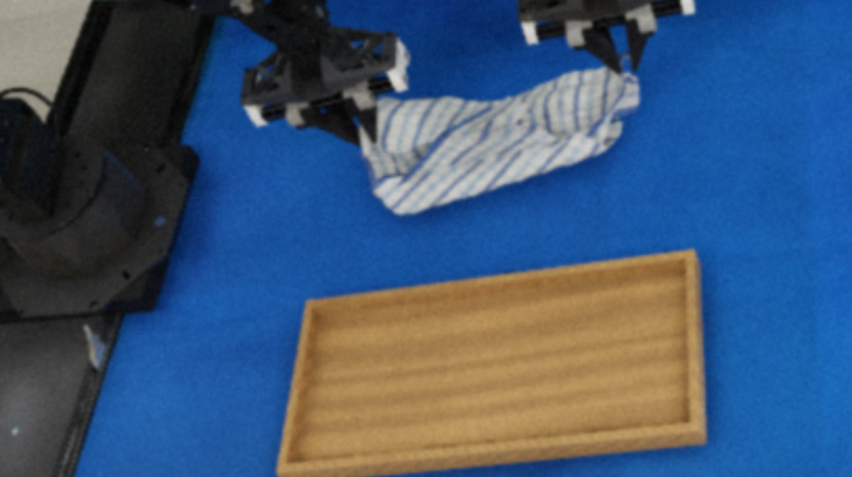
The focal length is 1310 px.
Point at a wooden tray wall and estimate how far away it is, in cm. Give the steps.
Position in the image: (461, 289)
Endpoints: (305, 307), (696, 259)
Size in pixels = sqrt((696 - 305)**2 + (307 - 259)**2) = 394 px
Real size ~ 36.9 cm
Distance = focal length * real size / size in pixels = 1310 * 36.9 / 394 = 122.7 cm
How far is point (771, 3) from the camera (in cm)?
132.5
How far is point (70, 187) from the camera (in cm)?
127.5
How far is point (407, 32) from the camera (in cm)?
144.5
